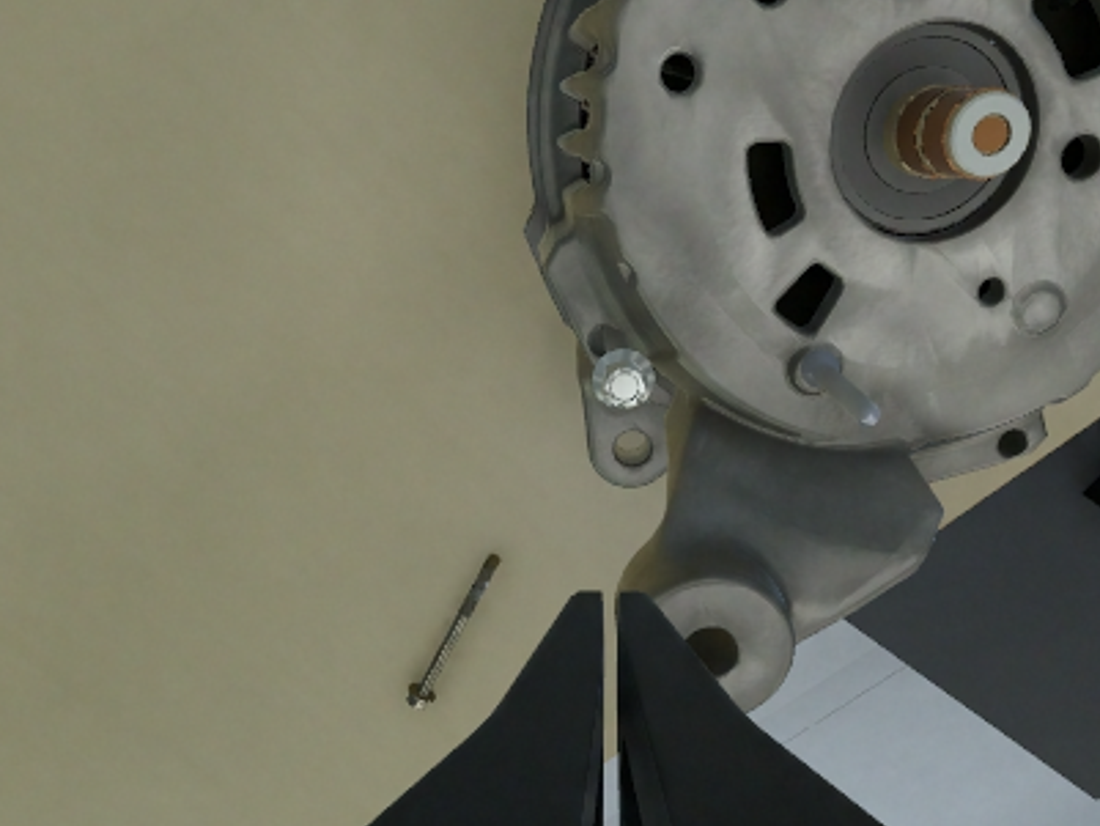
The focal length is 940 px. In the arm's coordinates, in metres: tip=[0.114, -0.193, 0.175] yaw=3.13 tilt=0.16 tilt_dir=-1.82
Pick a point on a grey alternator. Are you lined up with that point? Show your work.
Grey alternator: at (895, 163)
Going straight down, the gripper lands at: (573, 297)
Offset right in the image ~ 0.051 m
Offset up in the image ~ 0.047 m
Image right, in the arm's axes = (cos(yaw), sin(yaw)) = (cos(3.13), sin(3.13)) = (-1.000, 0.012)
Image up, in the arm's axes = (-sin(yaw), cos(yaw)) = (-0.012, -1.000)
Move = offset right * image right + offset up * image up = 0.051 * (-1.000, 0.012) + 0.047 * (-0.012, -1.000) = (-0.052, -0.046) m
New position = tip + move = (0.114, -0.193) + (-0.052, -0.046) = (0.062, -0.239) m
Length of the move = sqrt((-0.052)**2 + (-0.046)**2) = 0.069 m
Lined up (within 0.02 m)? 0.069 >= 0.02, so no
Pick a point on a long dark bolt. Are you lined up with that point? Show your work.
Long dark bolt: at (423, 690)
Going straight down, the gripper lands at: (573, 297)
Offset right in the image ~ -0.054 m
Offset up in the image ~ -0.137 m
Image right, in the arm's axes = (cos(yaw), sin(yaw)) = (cos(3.13), sin(3.13)) = (-1.000, 0.012)
Image up, in the arm's axes = (-sin(yaw), cos(yaw)) = (-0.012, -1.000)
Move = offset right * image right + offset up * image up = -0.054 * (-1.000, 0.012) + (-0.137) * (-0.012, -1.000) = (0.056, 0.136) m
New position = tip + move = (0.114, -0.193) + (0.056, 0.136) = (0.170, -0.057) m
Length of the move = sqrt(0.056**2 + 0.136**2) = 0.147 m
Lined up (within 0.02 m)? 0.147 >= 0.02, so no
